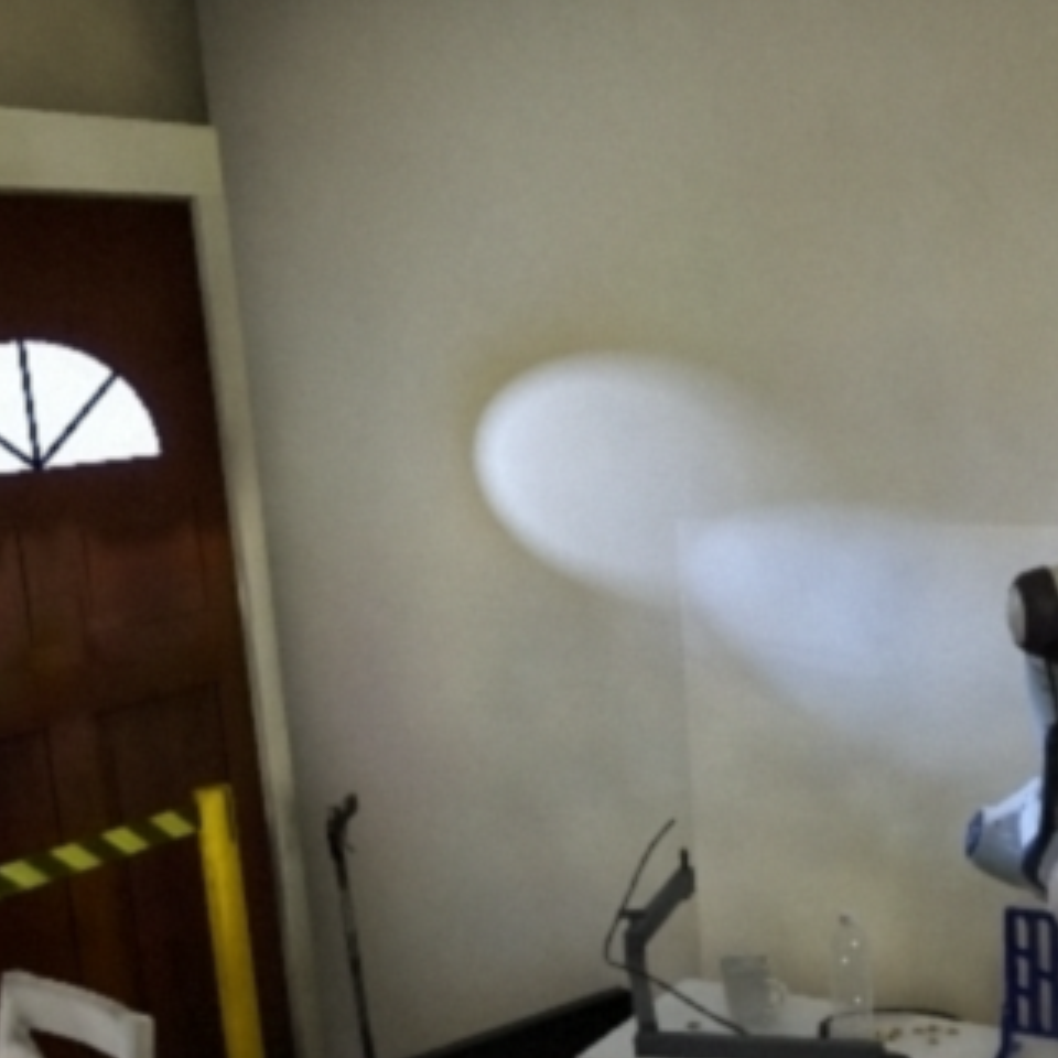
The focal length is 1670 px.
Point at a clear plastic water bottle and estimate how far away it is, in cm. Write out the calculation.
Location: (851, 980)
Opposite edges: (851, 923), (851, 1030)
Size in the image = 1030 − 923 = 107 px
Actual size ≈ 17.7 cm
Depth = focal length × actual size / size in the image = 1670 × 17.7 / 107 = 276.3 cm
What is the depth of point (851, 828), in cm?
283.9
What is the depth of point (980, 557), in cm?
260.5
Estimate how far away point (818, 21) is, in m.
2.551
